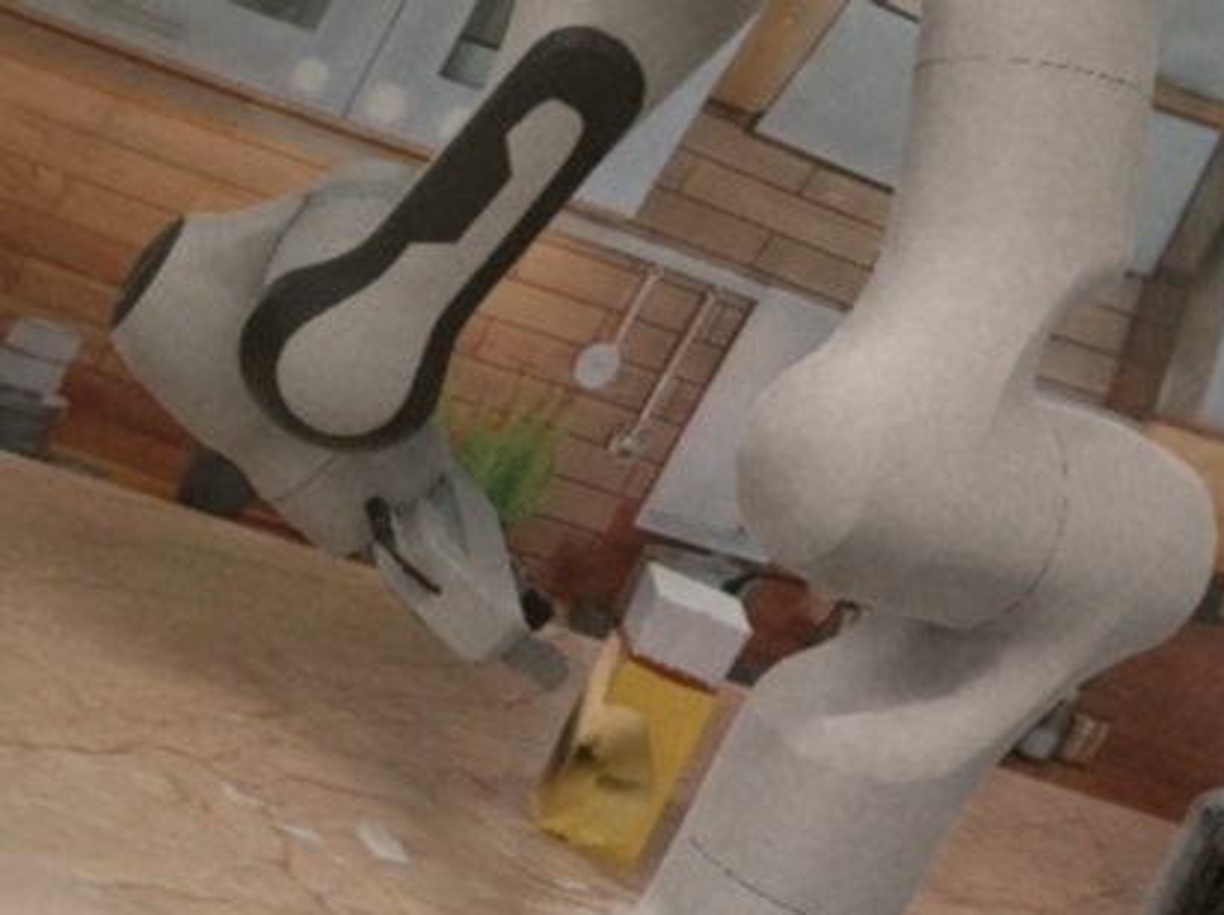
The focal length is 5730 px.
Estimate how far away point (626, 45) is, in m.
2.737
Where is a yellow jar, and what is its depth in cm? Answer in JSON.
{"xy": [647, 744], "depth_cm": 299.2}
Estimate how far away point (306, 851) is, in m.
2.798
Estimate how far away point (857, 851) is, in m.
2.576
